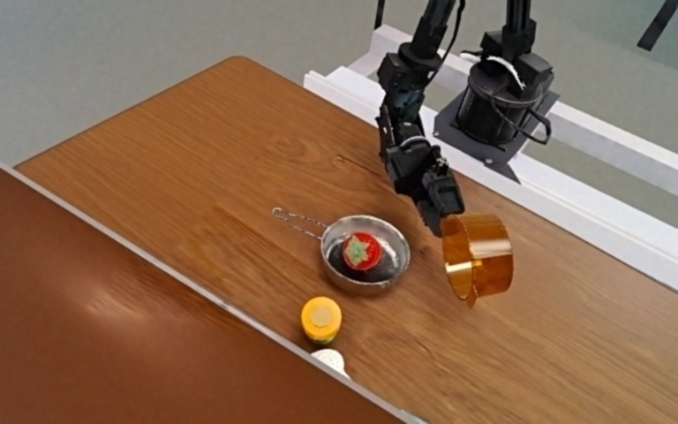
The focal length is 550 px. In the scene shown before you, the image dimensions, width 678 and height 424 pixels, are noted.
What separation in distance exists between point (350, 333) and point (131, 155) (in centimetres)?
35.4

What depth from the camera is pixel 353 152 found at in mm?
737

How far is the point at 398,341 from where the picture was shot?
21.45 inches

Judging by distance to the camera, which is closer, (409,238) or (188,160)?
(409,238)

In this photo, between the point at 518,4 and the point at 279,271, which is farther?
the point at 518,4

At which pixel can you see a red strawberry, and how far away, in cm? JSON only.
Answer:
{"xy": [366, 253], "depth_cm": 57.1}

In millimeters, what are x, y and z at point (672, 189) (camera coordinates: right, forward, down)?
(496, 813, -34)

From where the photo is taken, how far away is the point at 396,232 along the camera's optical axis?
1.991ft

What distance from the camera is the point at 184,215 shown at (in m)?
0.621

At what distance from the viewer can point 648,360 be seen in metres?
0.568

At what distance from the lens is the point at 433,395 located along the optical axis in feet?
1.673

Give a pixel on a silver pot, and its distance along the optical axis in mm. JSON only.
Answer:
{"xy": [395, 246], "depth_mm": 615}

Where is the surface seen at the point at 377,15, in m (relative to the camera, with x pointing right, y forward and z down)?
(0.067, 0.957, -0.344)

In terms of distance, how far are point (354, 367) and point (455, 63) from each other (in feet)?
1.941

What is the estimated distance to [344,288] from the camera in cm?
57.2

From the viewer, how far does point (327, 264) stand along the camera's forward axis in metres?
0.575

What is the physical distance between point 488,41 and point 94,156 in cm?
52.2

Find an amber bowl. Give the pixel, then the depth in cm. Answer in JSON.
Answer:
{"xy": [475, 261], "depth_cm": 48.7}

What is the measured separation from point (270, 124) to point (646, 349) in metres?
0.527

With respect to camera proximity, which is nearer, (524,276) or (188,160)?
(524,276)
